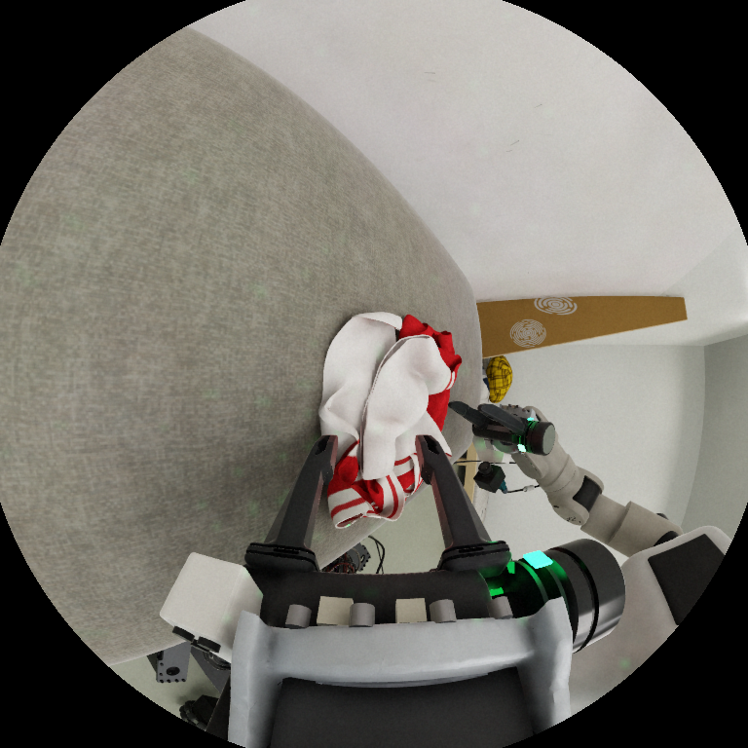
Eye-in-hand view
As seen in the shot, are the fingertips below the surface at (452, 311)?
yes

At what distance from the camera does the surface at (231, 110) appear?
about 8.9 centimetres

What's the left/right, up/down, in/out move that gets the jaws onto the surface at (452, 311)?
12.3 centimetres right, 4.0 centimetres up and 29.7 centimetres forward

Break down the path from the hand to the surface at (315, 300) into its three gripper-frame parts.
3.7 centimetres left, 7.1 centimetres up and 3.6 centimetres forward

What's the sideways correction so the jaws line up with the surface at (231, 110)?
8.5 centimetres left

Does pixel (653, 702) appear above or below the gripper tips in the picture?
below

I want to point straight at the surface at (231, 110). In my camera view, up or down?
up

